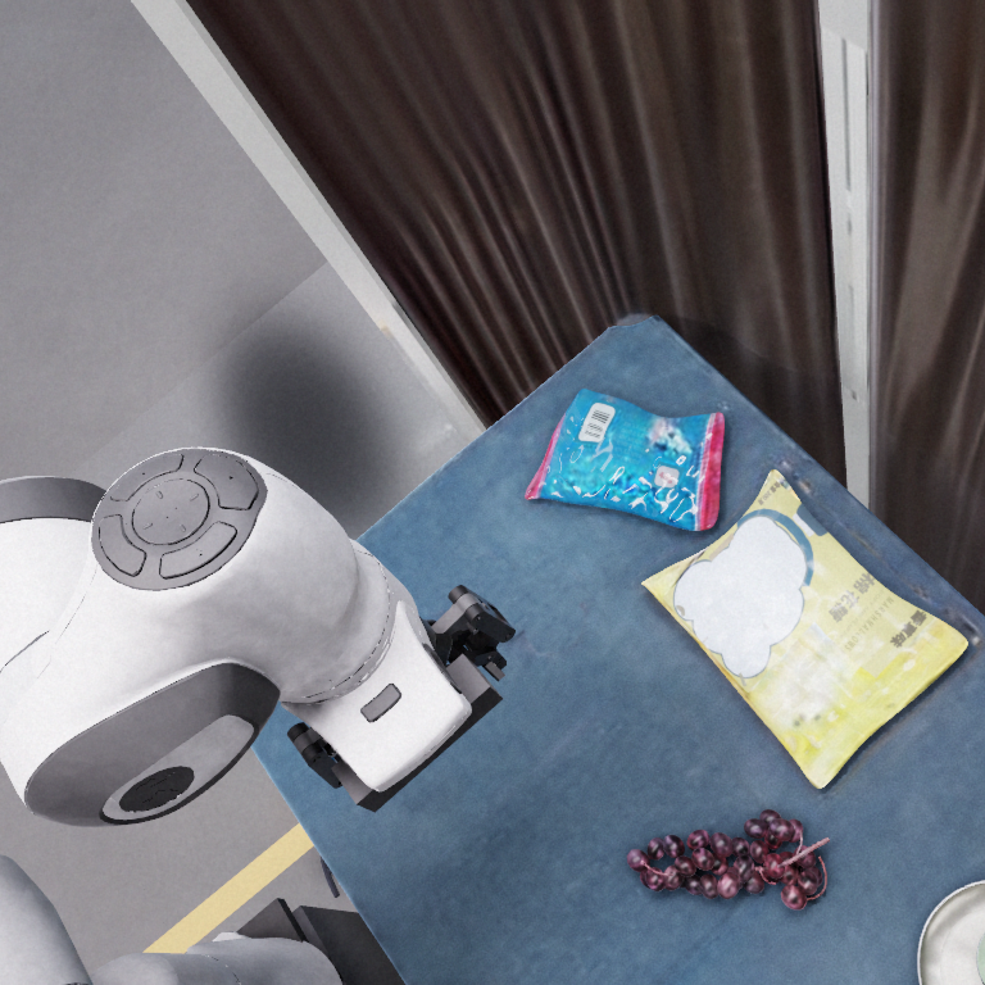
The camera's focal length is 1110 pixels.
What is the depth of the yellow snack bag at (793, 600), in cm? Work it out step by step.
True size: about 22.6 cm
Endpoints: (730, 528), (893, 716)
Size in pixels = sqrt((893 - 730)^2 + (716 - 528)^2) = 249 px
Distance from the camera = focal length * true size / size in pixels = 1110 * 22.6 / 249 = 100.7 cm
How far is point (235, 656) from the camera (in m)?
0.484
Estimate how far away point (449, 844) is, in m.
1.013
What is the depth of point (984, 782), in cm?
94.0
